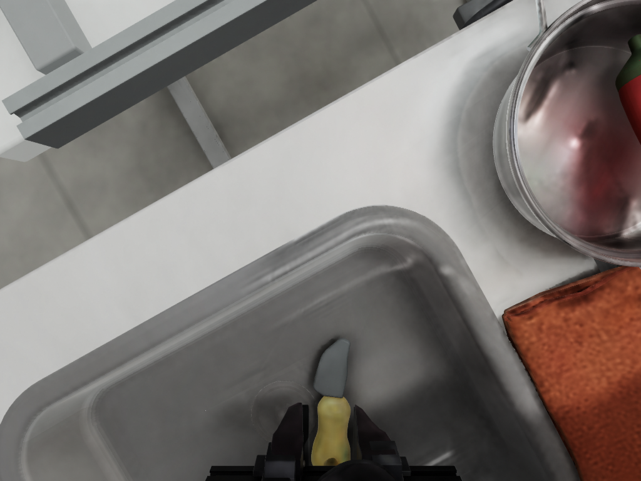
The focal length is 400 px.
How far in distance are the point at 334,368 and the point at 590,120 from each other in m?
0.164

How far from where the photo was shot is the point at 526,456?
19.6 centimetres

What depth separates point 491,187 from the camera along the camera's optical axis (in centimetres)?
17.7

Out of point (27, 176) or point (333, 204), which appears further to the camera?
point (27, 176)

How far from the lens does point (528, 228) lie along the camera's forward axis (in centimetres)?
17.8

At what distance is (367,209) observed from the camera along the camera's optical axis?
0.175 metres

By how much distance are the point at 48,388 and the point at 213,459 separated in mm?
96

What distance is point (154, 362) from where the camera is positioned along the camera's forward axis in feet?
0.723

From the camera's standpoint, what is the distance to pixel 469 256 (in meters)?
0.178

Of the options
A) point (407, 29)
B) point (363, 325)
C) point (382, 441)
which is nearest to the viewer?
point (382, 441)

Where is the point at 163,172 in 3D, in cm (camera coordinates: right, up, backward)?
(-27.0, 11.7, -69.2)

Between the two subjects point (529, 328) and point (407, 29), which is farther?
point (407, 29)

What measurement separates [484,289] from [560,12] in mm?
123

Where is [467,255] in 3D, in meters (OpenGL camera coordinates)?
(0.065, -0.007, -0.178)

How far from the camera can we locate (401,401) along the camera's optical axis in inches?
8.85

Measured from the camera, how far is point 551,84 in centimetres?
16.6

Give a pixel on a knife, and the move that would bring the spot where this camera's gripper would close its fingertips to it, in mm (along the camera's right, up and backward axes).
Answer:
[333, 421], offset (2, -3, -11)

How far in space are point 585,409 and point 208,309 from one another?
0.552ft
